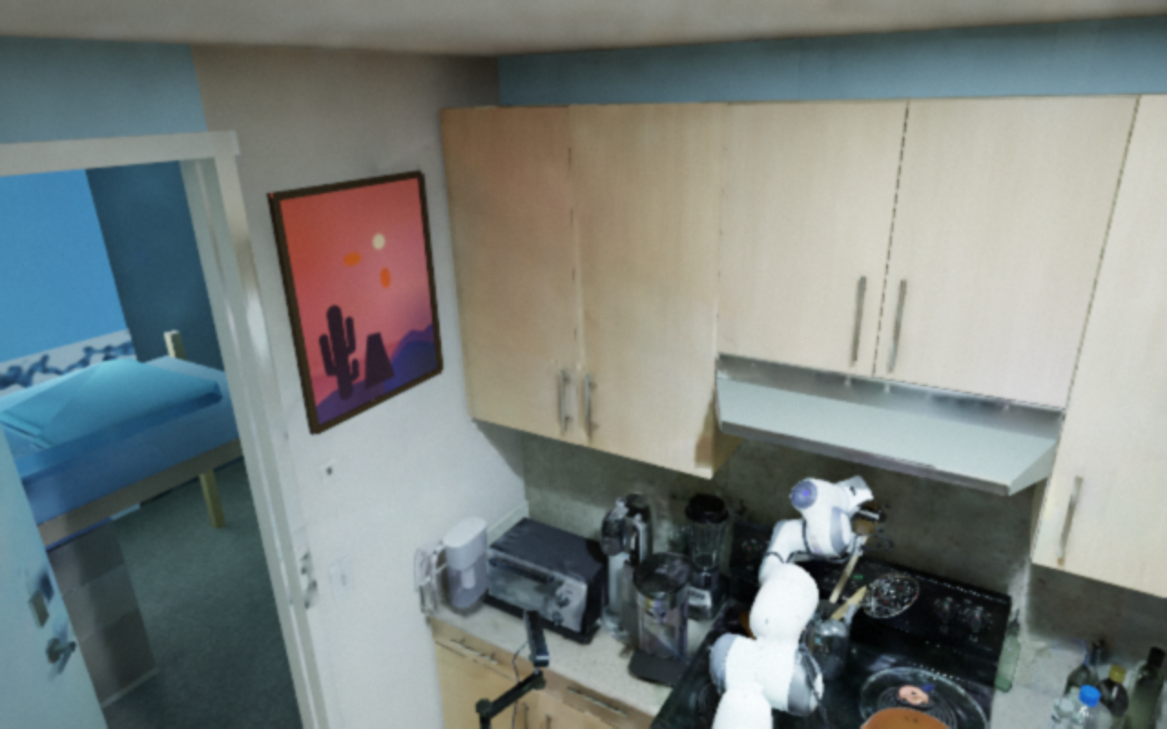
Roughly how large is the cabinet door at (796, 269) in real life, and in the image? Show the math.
True size ≈ 60.0 cm
Edges: (785, 362), (817, 104)
Apparent size = √((817 - 785)² + (362 - 104)²) = 260 px
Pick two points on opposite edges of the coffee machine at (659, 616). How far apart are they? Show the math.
True size ≈ 37.3 cm
Edges: (656, 685), (662, 552)
Apparent size = √((662 - 656)² + (685 - 552)²) = 133 px
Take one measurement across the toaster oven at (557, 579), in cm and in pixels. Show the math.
True size ≈ 43.7 cm
Edges: (485, 549), (608, 600)
Apparent size = √((608 - 485)² + (600 - 549)²) = 133 px
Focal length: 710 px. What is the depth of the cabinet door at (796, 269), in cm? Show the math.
Depth = focal length × true size / apparent size = 710 × 60.0 / 260 = 163.8 cm
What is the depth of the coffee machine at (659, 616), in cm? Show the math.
Depth = focal length × true size / apparent size = 710 × 37.3 / 133 = 199.1 cm
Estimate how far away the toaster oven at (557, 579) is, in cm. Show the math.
Depth = focal length × true size / apparent size = 710 × 43.7 / 133 = 233.3 cm
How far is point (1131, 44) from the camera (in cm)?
147.1
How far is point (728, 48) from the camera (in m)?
1.891
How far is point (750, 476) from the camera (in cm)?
226.8
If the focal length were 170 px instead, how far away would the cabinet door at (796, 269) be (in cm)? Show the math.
Depth = focal length × true size / apparent size = 170 × 60.0 / 260 = 39.2 cm
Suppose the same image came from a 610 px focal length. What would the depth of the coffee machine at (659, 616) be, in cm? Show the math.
Depth = focal length × true size / apparent size = 610 × 37.3 / 133 = 171.1 cm
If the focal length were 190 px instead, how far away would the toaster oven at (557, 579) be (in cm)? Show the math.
Depth = focal length × true size / apparent size = 190 × 43.7 / 133 = 62.4 cm
